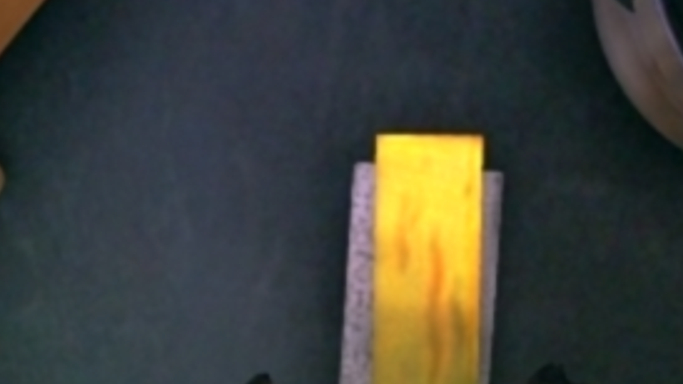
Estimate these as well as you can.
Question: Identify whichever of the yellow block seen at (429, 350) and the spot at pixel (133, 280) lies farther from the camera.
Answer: The spot at pixel (133, 280)

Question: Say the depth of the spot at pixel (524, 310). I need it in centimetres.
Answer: 17.8 cm

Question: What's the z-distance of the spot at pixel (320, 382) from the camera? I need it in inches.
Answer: 7.2 in

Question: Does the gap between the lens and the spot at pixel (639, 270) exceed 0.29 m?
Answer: No

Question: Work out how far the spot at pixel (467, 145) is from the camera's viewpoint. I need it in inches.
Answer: 5.9 in

